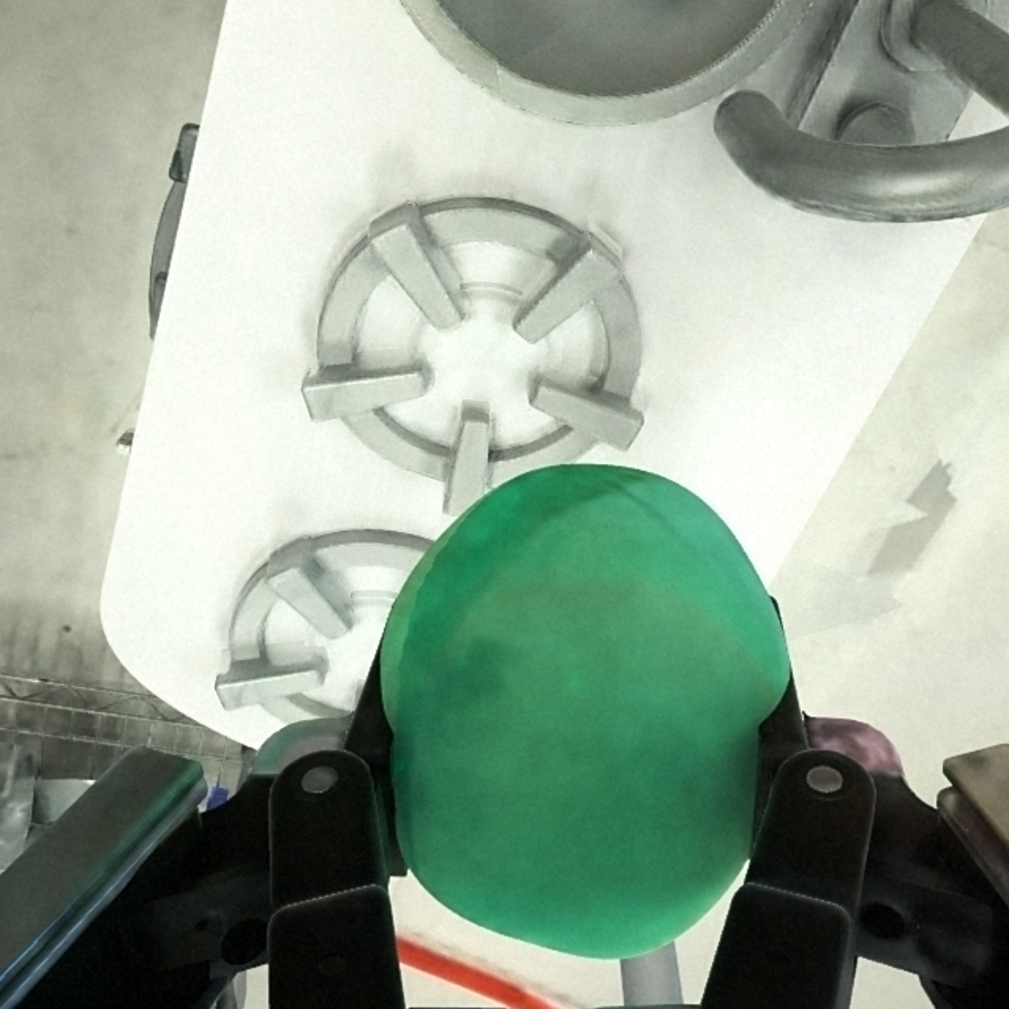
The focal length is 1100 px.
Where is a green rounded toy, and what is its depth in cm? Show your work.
Position in the image: (646, 689)
Edge pixels: (521, 940), (629, 467)
Apparent span = sqrt((629 - 521)^2 + (940 - 467)^2) = 485 px
Physical span ≈ 6.3 cm
Depth = focal length * physical span / apparent span = 1100 * 6.3 / 485 = 14.3 cm
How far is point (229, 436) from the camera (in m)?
0.468
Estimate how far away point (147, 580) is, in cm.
50.3
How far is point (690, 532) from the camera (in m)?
0.147
